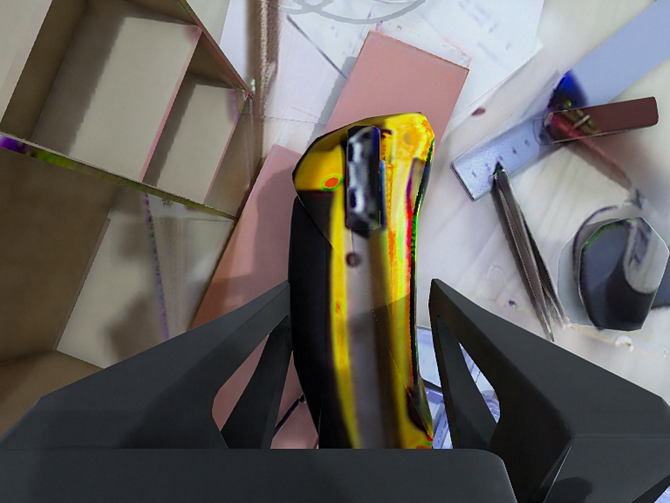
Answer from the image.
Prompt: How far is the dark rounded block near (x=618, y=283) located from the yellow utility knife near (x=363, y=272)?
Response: The distance is about 16.5 centimetres.

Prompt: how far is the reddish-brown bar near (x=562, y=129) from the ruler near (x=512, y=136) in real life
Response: Best guess: 2.8 centimetres.

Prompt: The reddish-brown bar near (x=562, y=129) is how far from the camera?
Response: Roughly 16.5 centimetres from the viewpoint.

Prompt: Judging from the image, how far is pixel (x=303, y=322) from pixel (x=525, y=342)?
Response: roughly 7.2 centimetres

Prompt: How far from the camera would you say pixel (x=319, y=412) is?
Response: Pixel (x=319, y=412) sits about 10.7 centimetres away.

